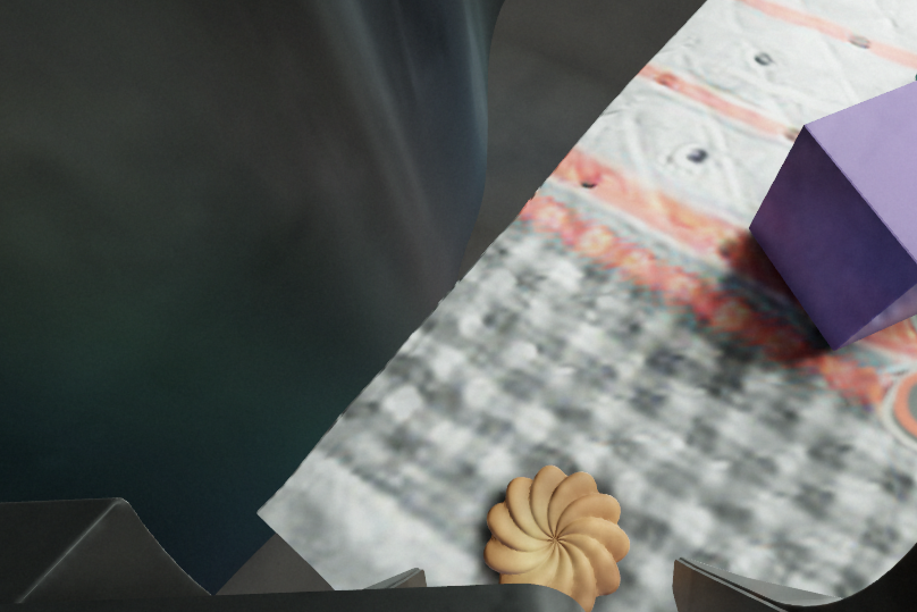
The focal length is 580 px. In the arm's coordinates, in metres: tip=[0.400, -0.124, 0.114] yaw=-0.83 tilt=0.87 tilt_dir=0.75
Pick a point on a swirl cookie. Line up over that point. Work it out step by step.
Swirl cookie: pixel (535, 527)
Spot straight below the gripper: (551, 576)
Offset right in the picture ≈ -0.005 m
Offset up in the picture ≈ 0.015 m
Picture right, in the arm's axes = (cos(yaw), sin(yaw)) = (cos(-0.83), sin(-0.83)) = (0.675, -0.738)
Picture up, in the arm's axes = (-sin(yaw), cos(yaw)) = (0.738, 0.675)
Move = offset right · picture right + offset up · picture up = -0.005 · (0.675, -0.738) + 0.015 · (0.738, 0.675) = (0.008, 0.014) m
Goal = tip + move = (0.400, -0.124) + (0.008, 0.014) = (0.408, -0.110) m
Length of the move = √(0.008² + 0.014²) = 0.016 m
Already lined up (within 0.02 m)? 0.016 < 0.02, so yes
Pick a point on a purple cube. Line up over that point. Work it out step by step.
Purple cube: pixel (850, 198)
Spot straight below the gripper: (551, 576)
Offset right in the picture ≈ 0.097 m
Offset up in the picture ≈ 0.101 m
Picture right, in the arm's axes = (cos(yaw), sin(yaw)) = (cos(-0.83), sin(-0.83)) = (0.675, -0.738)
Picture up, in the arm's axes = (-sin(yaw), cos(yaw)) = (0.738, 0.675)
Move = offset right · picture right + offset up · picture up = 0.097 · (0.675, -0.738) + 0.101 · (0.738, 0.675) = (0.140, -0.003) m
Goal = tip + move = (0.400, -0.124) + (0.140, -0.003) = (0.540, -0.127) m
Length of the move = √(0.140² + (-0.003)²) = 0.140 m
Already lined up (within 0.02 m)? 0.140 ≥ 0.02, so no
